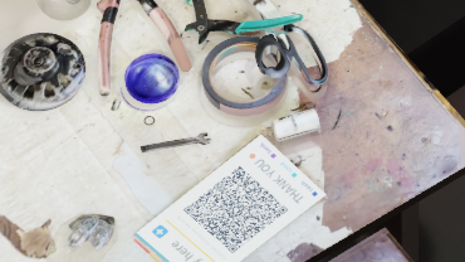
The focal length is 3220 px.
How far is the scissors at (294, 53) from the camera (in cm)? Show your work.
Physical size: about 9.8 cm
Edge pixels: (256, 46), (325, 59)
Size in the image = sqrt((325 - 256)^2 + (59 - 46)^2) = 70 px
Depth = focal length * physical size / size in the image = 3220 * 9.8 / 70 = 450.8 cm
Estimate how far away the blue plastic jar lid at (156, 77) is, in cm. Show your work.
Physical size: about 7.5 cm
Edge pixels: (125, 83), (179, 73)
Size in the image = sqrt((179 - 125)^2 + (83 - 73)^2) = 55 px
Depth = focal length * physical size / size in the image = 3220 * 7.5 / 55 = 439.1 cm
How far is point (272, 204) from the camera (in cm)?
429.4
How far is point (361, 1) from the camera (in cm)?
513.9
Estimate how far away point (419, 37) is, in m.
5.100
